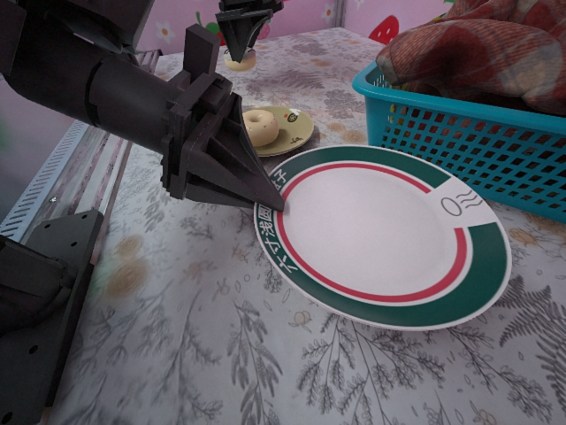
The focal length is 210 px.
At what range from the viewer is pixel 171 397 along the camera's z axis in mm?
150

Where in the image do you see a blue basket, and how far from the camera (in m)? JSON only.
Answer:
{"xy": [556, 127], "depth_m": 0.148}

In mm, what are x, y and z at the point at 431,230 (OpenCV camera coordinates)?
(117, 14, 164)

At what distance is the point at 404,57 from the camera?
0.185m

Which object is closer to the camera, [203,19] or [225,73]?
[225,73]

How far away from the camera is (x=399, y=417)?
136mm

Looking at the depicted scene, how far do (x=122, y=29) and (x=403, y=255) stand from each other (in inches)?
10.25

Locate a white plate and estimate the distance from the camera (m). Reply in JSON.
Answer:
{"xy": [341, 258], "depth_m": 0.150}

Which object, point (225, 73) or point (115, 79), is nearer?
point (115, 79)

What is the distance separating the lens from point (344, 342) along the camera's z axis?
164mm

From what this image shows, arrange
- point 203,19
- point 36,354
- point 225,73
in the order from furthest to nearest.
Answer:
point 203,19 > point 225,73 > point 36,354

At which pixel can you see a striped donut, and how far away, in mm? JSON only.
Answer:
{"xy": [248, 64], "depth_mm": 439}

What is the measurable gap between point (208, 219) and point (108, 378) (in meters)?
0.158

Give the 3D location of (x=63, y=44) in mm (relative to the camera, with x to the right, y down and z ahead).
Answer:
(-143, -109, 136)

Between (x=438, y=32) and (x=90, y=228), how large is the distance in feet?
1.266

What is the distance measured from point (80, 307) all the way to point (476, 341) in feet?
1.121

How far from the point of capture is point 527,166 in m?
0.201

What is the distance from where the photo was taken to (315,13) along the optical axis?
2.746 feet

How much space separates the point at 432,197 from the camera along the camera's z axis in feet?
0.612

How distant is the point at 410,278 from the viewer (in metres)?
0.138
